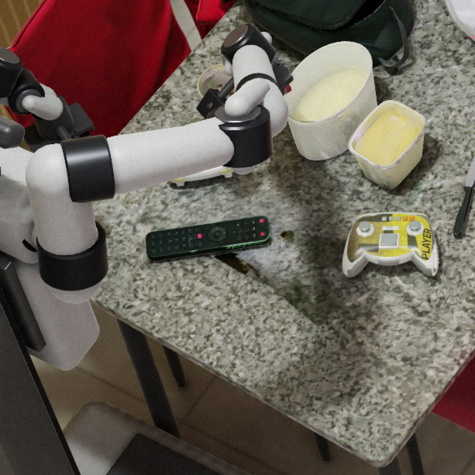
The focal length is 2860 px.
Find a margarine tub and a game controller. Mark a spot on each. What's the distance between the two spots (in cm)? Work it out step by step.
Margarine tub: at (387, 160), depth ~ 447.9 cm
Game controller: at (365, 244), depth ~ 440.9 cm
Difference in the image plane ~ 13.6 cm
Depth difference = 447.9 - 440.9 = 7.0 cm
Total distance = sqrt(difference in the image plane**2 + depth difference**2) = sqrt(13.6**2 + 7.0**2) = 15.3 cm
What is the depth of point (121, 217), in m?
4.550
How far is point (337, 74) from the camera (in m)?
4.597
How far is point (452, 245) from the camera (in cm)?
444.3
